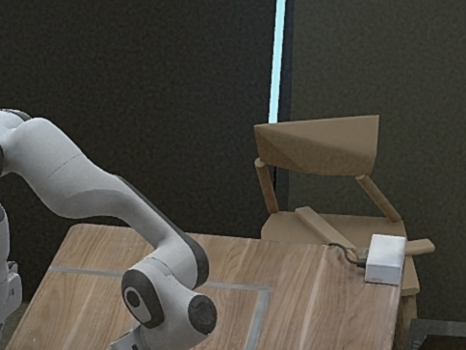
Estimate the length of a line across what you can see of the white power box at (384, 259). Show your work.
Actual size ≈ 7.4 cm
Endpoints: (367, 258), (403, 261)
Size in pixels = √((403 − 367)² + (261 − 258)²) = 36 px
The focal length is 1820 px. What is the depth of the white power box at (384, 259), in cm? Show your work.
Depth = focal length × actual size / size in pixels = 1820 × 7.4 / 36 = 374.1 cm
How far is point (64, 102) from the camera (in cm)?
512.5
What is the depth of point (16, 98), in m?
5.14
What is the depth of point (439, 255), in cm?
517.7
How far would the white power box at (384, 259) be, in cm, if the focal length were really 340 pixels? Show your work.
Depth = focal length × actual size / size in pixels = 340 × 7.4 / 36 = 69.9 cm
